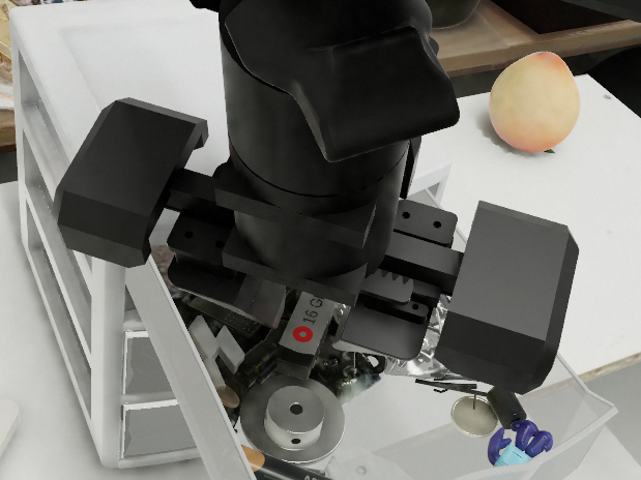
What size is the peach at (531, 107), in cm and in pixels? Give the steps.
Actual size ≈ 7.9 cm
Edge pixels: (507, 142), (565, 62)
Size in the image = √((565 - 507)² + (142 - 62)²) = 99 px
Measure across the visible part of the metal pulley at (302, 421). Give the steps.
Actual size ≈ 4.6 cm
Edge pixels: (243, 399), (342, 436)
Size in the image = √((342 - 243)² + (436 - 399)²) = 106 px
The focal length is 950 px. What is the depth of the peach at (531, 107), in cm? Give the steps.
Depth = focal length · actual size / size in the image = 950 · 7.9 / 99 = 75.8 cm
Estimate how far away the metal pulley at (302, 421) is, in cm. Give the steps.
Depth = focal length · actual size / size in the image = 950 · 4.6 / 106 = 41.2 cm
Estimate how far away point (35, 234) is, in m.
0.610
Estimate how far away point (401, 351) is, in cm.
34.6
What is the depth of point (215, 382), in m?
0.399
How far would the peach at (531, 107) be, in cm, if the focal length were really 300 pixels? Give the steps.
Depth = focal length · actual size / size in the image = 300 · 7.9 / 99 = 23.9 cm
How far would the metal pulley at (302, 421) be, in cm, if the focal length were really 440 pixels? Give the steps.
Depth = focal length · actual size / size in the image = 440 · 4.6 / 106 = 19.1 cm
